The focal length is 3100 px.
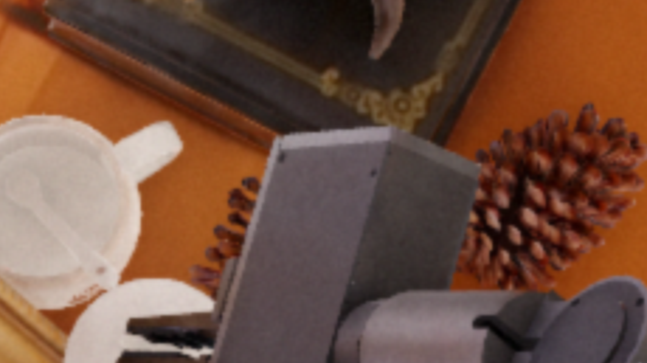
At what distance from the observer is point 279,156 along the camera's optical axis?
120.8 cm

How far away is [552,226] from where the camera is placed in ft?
4.662

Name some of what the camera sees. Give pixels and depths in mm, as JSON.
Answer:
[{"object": "brown pine cone", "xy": [541, 175], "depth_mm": 1428}, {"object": "white spoon", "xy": [94, 268], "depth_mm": 1387}]

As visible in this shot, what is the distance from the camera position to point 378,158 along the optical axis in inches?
45.19

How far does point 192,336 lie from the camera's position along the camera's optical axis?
125.0cm

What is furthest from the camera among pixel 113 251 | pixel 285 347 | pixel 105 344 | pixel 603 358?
pixel 113 251

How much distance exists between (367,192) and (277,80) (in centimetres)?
29.0

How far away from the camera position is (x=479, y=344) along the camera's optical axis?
1050 mm

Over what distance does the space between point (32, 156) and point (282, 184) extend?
0.995 feet

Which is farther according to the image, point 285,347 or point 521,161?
point 521,161

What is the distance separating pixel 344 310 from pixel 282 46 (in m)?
0.319

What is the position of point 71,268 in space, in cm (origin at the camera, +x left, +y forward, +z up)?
(12.0, 147.2, -4.1)

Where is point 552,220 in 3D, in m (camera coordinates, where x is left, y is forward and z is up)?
(-0.105, 1.432, -0.018)

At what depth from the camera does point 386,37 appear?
1334 mm

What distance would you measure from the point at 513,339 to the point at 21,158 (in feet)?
1.530

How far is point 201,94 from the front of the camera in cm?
143.7

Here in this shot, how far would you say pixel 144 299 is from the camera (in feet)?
4.292
